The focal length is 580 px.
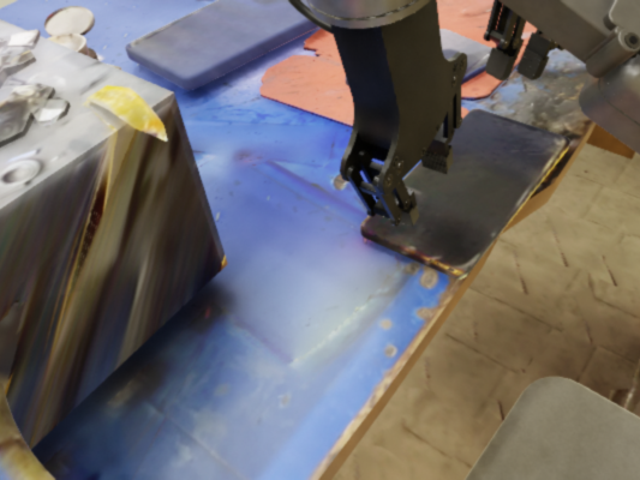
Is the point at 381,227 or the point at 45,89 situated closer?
the point at 45,89

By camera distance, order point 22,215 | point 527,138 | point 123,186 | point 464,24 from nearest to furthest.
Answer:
point 22,215 → point 123,186 → point 527,138 → point 464,24

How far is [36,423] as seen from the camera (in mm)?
281

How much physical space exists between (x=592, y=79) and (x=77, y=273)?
0.734 ft

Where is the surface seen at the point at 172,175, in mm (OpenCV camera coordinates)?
(-73, -32, 289)

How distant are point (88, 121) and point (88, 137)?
1.2 cm

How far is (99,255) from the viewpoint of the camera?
271 mm

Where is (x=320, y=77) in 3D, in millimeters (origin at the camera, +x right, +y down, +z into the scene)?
(0, -147, 523)

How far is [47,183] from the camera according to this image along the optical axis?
23.4cm

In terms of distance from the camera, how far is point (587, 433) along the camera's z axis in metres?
0.794

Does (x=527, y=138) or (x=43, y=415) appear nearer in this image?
(x=43, y=415)

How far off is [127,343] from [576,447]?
692 mm

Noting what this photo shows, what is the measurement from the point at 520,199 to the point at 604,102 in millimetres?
211

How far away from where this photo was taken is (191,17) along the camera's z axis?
22.75 inches

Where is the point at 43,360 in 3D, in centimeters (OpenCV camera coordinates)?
(-12.7, 5.6, 26.9)

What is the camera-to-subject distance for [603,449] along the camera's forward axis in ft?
2.553

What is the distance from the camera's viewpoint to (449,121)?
1.059 feet

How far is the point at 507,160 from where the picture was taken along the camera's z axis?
16.32 inches

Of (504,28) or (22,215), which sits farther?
(504,28)

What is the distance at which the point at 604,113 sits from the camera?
18.5 centimetres

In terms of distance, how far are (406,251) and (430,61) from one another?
0.134 meters

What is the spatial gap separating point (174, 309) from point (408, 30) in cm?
19.8

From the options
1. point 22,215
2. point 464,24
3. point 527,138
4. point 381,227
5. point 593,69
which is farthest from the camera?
point 464,24
